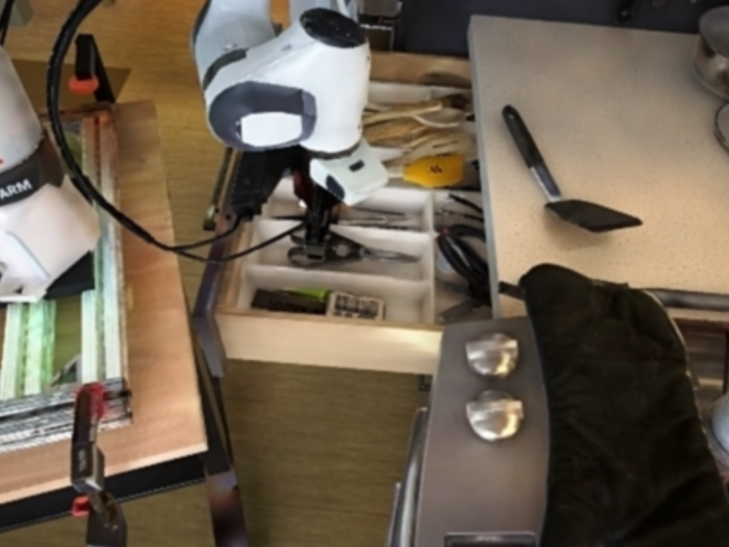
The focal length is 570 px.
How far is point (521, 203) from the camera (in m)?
0.775
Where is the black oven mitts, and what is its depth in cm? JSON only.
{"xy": [665, 518], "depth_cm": 45.9}
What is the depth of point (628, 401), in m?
0.514
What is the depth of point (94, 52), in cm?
82.4
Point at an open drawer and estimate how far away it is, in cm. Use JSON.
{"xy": [329, 337], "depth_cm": 76.0}
